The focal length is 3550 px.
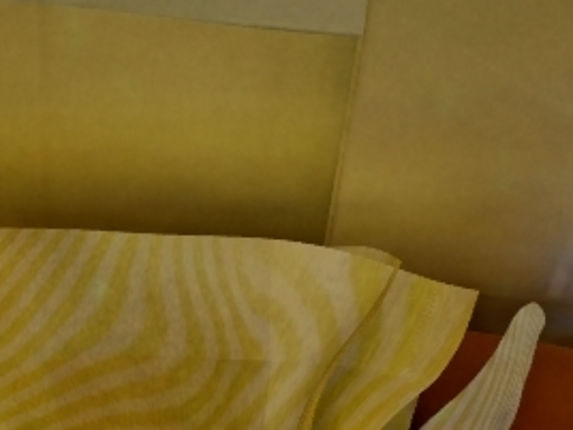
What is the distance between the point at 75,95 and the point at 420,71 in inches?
6.04

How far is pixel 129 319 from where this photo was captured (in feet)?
4.410

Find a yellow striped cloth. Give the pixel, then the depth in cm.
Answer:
[202, 369], 134.1 cm

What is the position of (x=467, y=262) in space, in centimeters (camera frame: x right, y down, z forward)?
(7.3, 1.9, 144.4)

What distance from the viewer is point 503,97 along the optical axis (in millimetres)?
1284

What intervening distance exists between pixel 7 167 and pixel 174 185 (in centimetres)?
6.8

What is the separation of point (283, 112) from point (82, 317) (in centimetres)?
11.0

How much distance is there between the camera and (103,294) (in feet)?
4.403

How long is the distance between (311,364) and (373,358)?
0.024 meters

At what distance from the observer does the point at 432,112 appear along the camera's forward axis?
4.269 feet

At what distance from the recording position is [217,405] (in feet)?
4.386

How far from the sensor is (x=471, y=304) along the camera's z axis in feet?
4.346

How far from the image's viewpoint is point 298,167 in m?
1.406

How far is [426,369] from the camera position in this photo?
1.311 meters

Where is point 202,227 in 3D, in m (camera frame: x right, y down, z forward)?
(-0.035, 0.005, 1.475)
